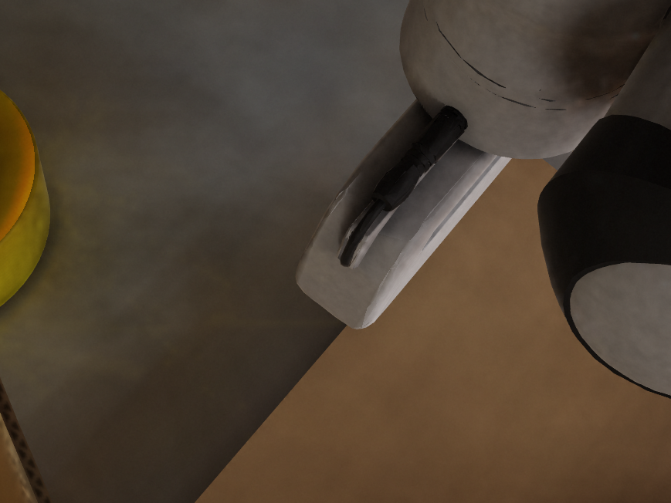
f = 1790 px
Point 567,170 vs point 329,210: is the first one nearer the camera? Write 1 for yes and 0 for no.
1

Tell me the distance between the camera and point 572,230. A rough figure will do.
about 21 inches

Between point 454,294 and point 335,443, how far is it? A rough figure will do.
about 3 inches

Quick one: point 454,294 nearer the lens than point 604,245? Write 1 for yes and 0 for no.
0

Depth reading at point 335,443? A rough figure will do.
about 28 inches

Calculate the distance from point 572,230 to point 329,210. A rough figure will do.
about 6 inches

In this picture, how far from the camera is point 558,141? A rough figure will do.
about 26 inches

Kindly provide the distance between point 567,170 and point 604,245. A rough figure will do.
about 1 inch

